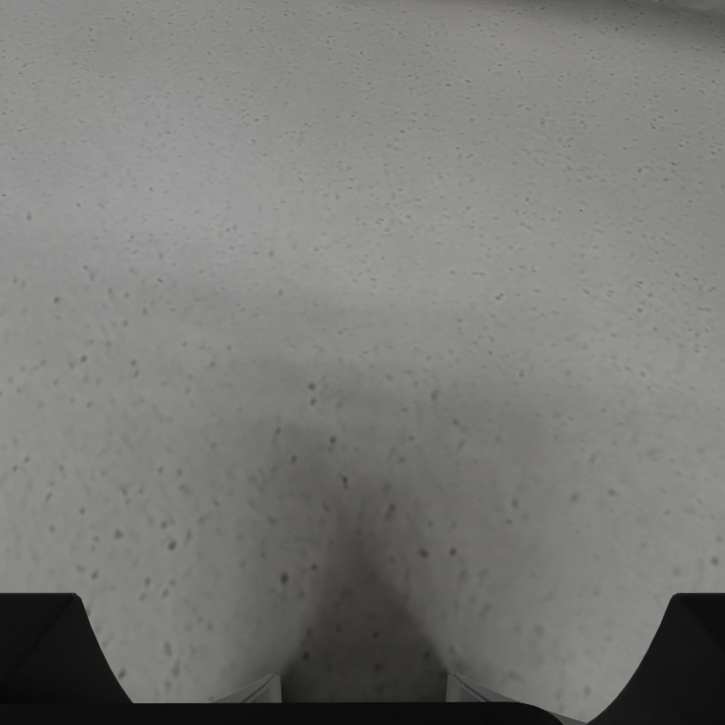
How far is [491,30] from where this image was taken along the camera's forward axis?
0.266 meters

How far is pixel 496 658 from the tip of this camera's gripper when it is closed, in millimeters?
38

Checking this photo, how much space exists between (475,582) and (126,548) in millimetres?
106

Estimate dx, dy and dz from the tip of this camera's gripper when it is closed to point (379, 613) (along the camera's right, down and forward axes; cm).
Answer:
(0.4, -1.5, 1.2)

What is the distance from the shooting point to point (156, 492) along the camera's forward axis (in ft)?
0.549

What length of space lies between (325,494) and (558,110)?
20.2 centimetres

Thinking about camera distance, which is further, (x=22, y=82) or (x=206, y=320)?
(x=22, y=82)

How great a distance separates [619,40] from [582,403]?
7.94 inches

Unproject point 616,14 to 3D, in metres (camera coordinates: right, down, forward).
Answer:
(0.132, -0.181, 0.271)

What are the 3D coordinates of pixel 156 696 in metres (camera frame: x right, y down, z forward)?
(-0.057, 0.092, 0.144)

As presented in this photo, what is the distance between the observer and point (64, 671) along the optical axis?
0.146ft

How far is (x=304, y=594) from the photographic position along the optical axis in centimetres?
15.4

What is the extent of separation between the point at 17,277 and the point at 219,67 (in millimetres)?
138

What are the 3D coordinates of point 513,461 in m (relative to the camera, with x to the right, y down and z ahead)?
(0.049, 0.032, 0.171)

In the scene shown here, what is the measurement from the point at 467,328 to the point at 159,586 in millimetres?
132

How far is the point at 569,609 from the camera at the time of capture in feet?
0.499

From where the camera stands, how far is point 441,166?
8.91 inches

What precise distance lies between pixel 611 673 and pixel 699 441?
7.9 cm

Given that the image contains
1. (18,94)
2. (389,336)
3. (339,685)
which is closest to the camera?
(339,685)

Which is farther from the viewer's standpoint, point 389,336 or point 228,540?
point 389,336

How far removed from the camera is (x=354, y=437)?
0.175 m

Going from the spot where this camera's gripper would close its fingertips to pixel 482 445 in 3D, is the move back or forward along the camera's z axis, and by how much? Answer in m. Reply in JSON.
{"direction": "forward", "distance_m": 0.033}

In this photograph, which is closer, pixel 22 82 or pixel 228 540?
pixel 228 540

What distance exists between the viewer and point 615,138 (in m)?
0.233

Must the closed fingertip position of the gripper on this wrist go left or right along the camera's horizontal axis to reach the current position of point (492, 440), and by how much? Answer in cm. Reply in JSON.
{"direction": "right", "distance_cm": 4.3}

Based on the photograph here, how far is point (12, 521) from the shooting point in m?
0.164

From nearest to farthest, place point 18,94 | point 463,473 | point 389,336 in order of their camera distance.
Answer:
point 463,473
point 389,336
point 18,94
